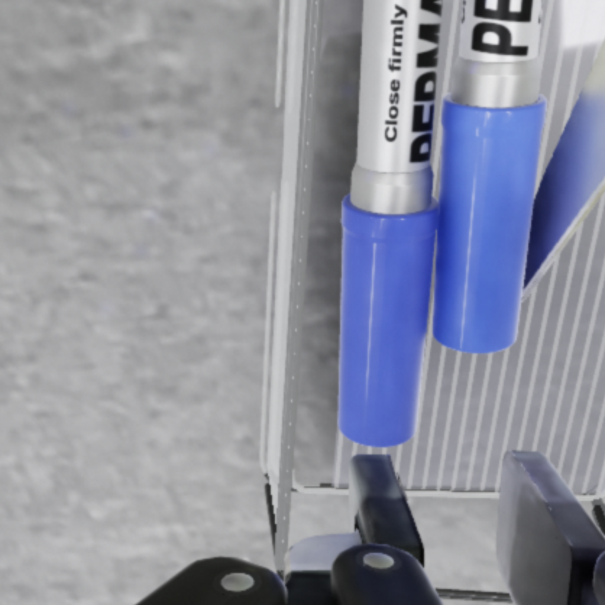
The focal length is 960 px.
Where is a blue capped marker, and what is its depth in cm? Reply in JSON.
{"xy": [385, 168], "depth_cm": 16.2}
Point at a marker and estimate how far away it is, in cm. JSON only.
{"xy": [515, 0], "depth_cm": 14.9}
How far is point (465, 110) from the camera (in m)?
0.157
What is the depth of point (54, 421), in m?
0.213
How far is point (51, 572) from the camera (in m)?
0.233
